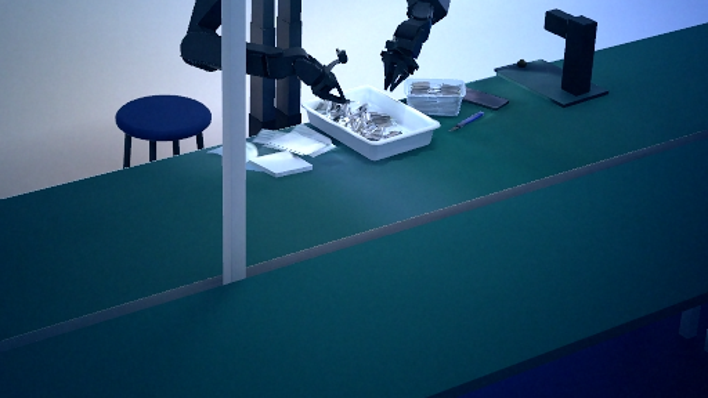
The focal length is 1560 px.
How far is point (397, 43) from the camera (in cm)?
437.4
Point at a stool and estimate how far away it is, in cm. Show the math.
Location: (190, 119)
Opposite edges: (124, 134), (211, 113)
Apparent size = √((211 − 124)² + (134 − 113)²) = 89 px
Physical size ≈ 29.9 cm
Distance = focal length × physical size ÷ apparent size = 1560 × 29.9 ÷ 89 = 524.1 cm
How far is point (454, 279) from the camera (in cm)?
369.3
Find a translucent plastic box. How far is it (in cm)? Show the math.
Location: (450, 107)
Opposite edges: (406, 97), (463, 97)
Apparent size = 463 − 406 = 57 px
Physical size ≈ 16.3 cm
Distance = focal length × physical size ÷ apparent size = 1560 × 16.3 ÷ 57 = 446.1 cm
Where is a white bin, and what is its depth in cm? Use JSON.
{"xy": [415, 120], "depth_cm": 439.8}
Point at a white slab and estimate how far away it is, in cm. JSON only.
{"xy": [274, 160], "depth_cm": 419.4}
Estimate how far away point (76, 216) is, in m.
3.91
